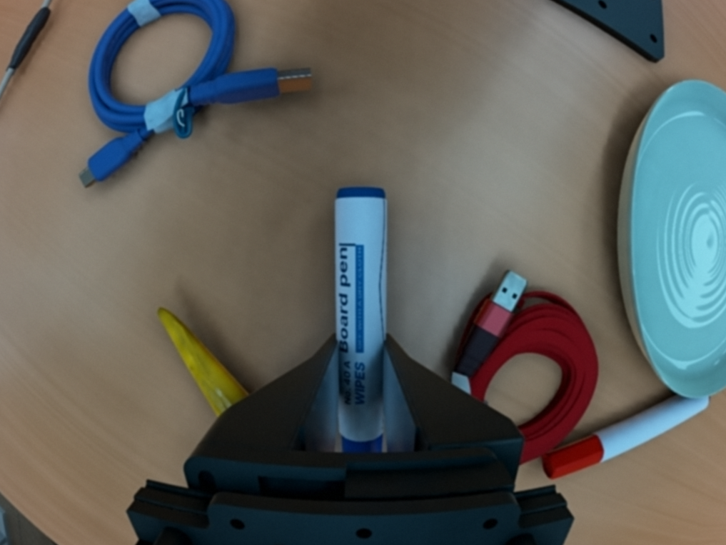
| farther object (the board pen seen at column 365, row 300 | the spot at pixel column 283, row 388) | The board pen seen at column 365, row 300. |
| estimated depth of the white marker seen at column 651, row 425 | 5.9 in. |
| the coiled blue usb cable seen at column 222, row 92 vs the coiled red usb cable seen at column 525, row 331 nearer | The coiled blue usb cable. |
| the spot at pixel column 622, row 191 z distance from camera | 5.6 in. |
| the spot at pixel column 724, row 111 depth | 5.2 in. |
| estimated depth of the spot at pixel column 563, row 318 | 5.9 in. |
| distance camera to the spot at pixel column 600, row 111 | 5.9 in. |
